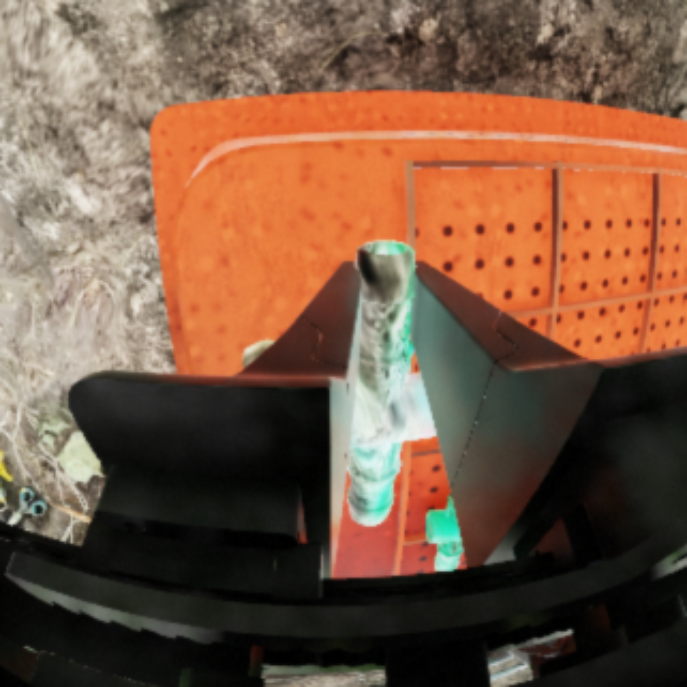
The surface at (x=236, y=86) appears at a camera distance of 34 cm.
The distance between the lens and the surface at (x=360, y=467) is 13 cm.
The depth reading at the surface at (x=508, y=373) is 6 cm.
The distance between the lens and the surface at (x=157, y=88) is 32 cm.
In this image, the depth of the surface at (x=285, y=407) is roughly 4 cm.
